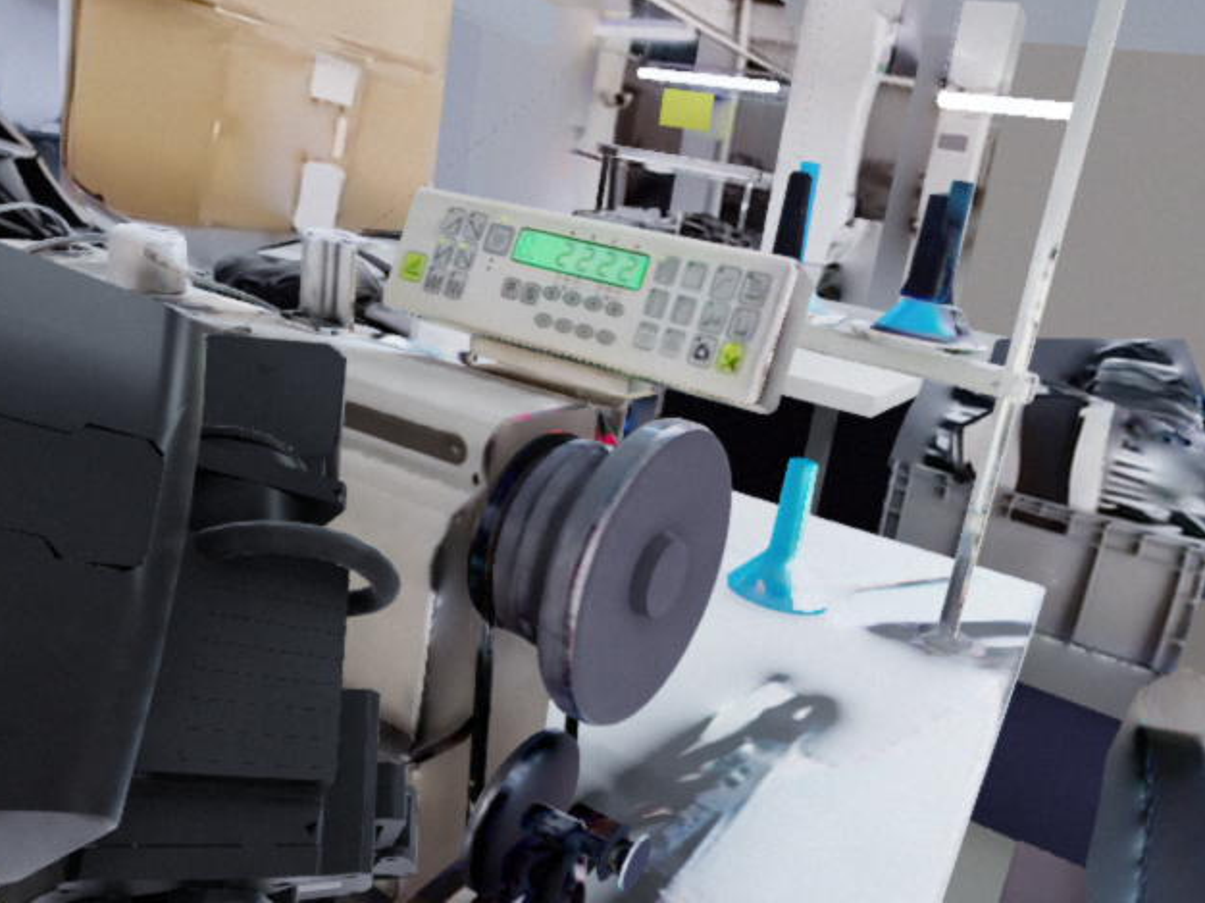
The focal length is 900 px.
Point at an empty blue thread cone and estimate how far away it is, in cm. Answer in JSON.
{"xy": [786, 588], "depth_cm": 81.4}
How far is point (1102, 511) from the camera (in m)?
1.68
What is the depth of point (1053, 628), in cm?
172.8
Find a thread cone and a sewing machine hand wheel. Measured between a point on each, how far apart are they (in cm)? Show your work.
Thread cone: at (934, 245), depth ~ 77.0 cm
Sewing machine hand wheel: at (597, 516), depth ~ 34.3 cm
Difference in the image plane ~ 31.6 cm
Depth difference = 77.0 - 34.3 = 42.7 cm
Distance = sqrt(difference in the image plane**2 + depth difference**2) = sqrt(31.6**2 + 42.7**2) = 53.1 cm
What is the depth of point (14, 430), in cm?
11.2
